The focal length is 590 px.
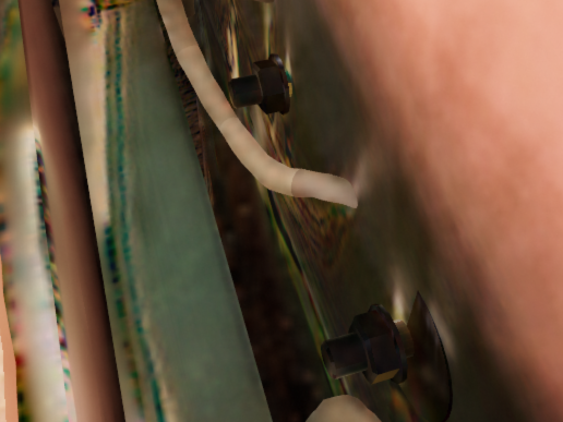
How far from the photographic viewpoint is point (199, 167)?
0.209 m

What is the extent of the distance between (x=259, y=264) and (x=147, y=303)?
22.5cm

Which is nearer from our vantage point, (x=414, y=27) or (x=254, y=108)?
(x=414, y=27)

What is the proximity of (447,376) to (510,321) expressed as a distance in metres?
0.039

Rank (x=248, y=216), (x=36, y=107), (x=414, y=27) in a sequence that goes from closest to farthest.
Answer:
(x=414, y=27), (x=36, y=107), (x=248, y=216)

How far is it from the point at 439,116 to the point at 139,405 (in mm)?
114

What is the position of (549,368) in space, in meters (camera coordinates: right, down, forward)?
(0.047, 0.028, 0.107)

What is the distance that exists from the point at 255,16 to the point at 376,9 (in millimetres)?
119

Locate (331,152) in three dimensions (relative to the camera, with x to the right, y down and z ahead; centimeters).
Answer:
(1.6, -1.9, 19.1)

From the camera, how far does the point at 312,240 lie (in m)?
0.243

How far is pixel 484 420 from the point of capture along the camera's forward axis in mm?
137

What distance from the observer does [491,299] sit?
0.393 ft

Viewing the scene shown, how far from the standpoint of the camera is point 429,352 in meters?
0.157

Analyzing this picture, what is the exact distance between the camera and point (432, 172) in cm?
12.9

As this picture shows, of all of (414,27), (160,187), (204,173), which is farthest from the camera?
(204,173)

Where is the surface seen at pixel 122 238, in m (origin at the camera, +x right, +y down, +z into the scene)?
(-0.053, 0.009, 0.193)

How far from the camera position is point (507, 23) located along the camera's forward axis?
9.2cm

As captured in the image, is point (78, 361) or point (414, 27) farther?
point (78, 361)

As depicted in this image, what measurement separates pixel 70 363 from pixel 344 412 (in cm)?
7.4

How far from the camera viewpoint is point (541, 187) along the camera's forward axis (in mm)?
95

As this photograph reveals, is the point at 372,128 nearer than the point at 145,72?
Yes

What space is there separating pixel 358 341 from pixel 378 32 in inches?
3.26

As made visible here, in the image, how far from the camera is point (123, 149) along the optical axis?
0.694 feet
